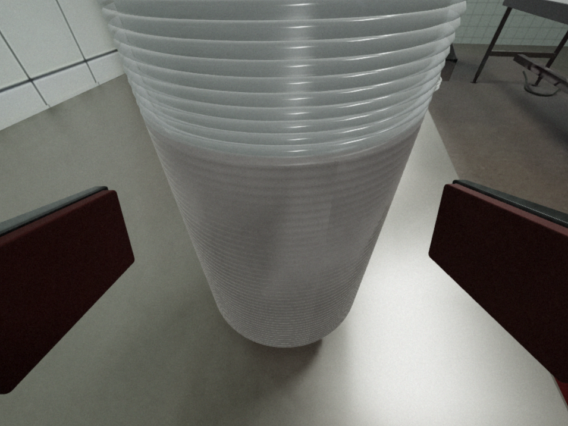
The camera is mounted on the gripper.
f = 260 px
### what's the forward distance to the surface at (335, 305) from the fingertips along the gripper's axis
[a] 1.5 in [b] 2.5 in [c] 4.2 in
[a] 1.5 in

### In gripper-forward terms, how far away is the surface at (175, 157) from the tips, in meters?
0.010 m

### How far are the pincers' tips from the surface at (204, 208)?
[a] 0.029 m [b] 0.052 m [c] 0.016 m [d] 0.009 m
[a] 0.029 m

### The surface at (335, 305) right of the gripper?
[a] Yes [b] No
[a] Yes

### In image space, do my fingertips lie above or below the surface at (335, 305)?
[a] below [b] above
[b] above

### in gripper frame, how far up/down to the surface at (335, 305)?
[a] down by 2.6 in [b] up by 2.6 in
[a] down by 2.6 in

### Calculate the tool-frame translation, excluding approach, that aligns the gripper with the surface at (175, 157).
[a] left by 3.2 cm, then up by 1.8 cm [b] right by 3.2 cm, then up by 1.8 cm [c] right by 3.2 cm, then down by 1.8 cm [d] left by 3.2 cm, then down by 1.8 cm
[a] left by 3.2 cm, then up by 1.8 cm

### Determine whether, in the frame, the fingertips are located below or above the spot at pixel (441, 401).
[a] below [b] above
[b] above

